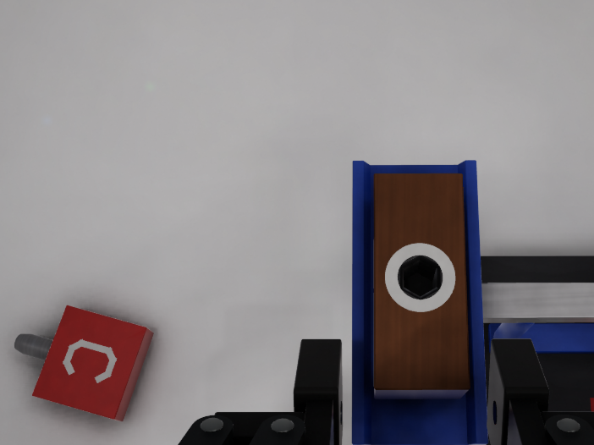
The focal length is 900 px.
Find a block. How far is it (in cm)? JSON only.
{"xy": [431, 222], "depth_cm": 18.2}
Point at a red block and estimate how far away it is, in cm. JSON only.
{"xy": [113, 353], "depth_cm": 24.7}
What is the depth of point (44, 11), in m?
0.291
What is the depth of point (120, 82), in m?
0.283
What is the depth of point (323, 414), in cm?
13.9
